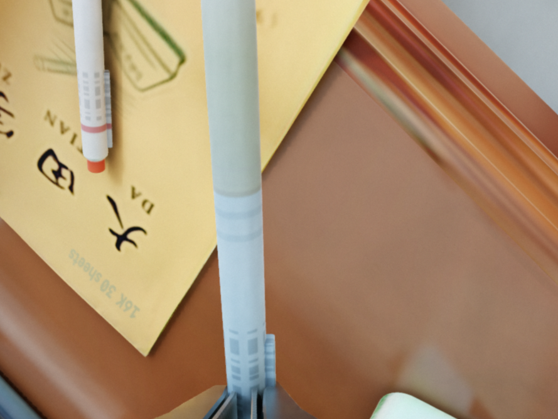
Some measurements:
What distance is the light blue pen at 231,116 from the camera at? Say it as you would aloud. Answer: eleven centimetres
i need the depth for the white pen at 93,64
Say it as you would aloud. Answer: twenty-five centimetres
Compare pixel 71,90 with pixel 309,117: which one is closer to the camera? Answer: pixel 309,117
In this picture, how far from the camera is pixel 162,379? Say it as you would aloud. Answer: thirty-five centimetres
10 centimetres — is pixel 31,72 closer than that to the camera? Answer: nope
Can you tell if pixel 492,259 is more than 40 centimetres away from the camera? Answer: nope
